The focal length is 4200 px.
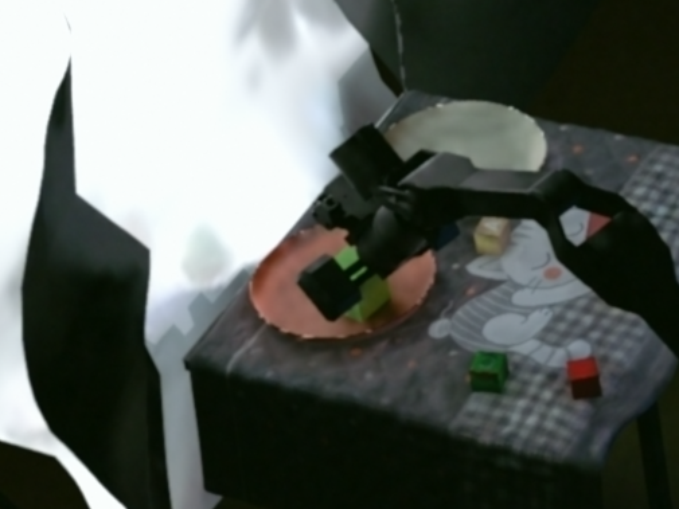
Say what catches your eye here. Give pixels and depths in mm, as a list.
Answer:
- small wooden block [491, 230]: 4465 mm
- small green cube [483, 368]: 4287 mm
- small red block [580, 372]: 4260 mm

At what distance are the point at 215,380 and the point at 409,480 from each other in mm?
239

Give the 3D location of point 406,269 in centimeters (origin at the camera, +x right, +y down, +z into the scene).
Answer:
(7.2, 1.6, 447.5)

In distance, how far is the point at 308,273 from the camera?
4.31 metres

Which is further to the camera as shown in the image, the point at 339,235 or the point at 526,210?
the point at 339,235

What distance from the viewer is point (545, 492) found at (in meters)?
4.24

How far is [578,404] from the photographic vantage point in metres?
4.26

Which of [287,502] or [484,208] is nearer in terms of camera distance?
[484,208]

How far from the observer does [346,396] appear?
432.7 centimetres

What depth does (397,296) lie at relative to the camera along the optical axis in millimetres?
4444

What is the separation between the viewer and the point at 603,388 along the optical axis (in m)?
4.28

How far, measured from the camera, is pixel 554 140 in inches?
181.77

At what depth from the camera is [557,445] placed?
4.22 meters

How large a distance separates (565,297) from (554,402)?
0.558 ft

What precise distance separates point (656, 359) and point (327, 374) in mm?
343

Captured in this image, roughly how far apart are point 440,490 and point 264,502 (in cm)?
23.7

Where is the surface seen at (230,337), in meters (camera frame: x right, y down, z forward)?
(-0.115, 0.088, 4.434)

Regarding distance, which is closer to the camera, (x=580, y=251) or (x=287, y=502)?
(x=580, y=251)
